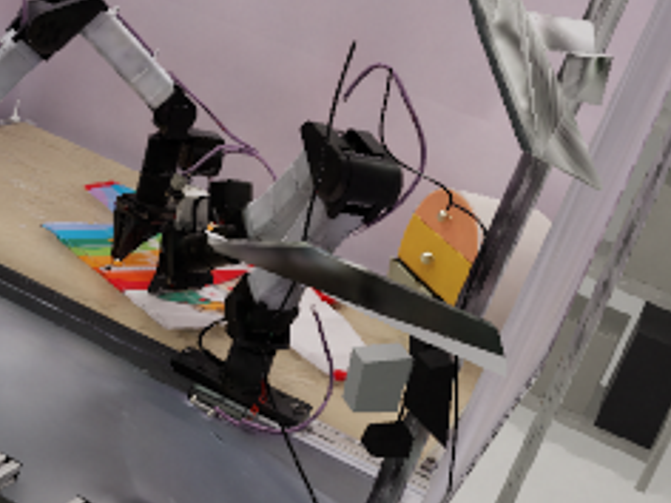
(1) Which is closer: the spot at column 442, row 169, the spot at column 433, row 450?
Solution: Closer: the spot at column 433, row 450
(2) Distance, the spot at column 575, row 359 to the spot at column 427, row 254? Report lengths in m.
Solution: The distance is about 0.4 m.
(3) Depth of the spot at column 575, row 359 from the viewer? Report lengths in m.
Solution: About 2.4 m.
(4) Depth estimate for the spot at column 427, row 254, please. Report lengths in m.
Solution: Approximately 2.2 m.
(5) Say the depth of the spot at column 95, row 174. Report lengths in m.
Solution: The depth is 2.5 m.
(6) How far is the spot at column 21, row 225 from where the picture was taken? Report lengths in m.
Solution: Roughly 2.1 m.
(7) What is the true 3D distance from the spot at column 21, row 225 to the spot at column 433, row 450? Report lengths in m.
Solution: It comes to 0.8 m.
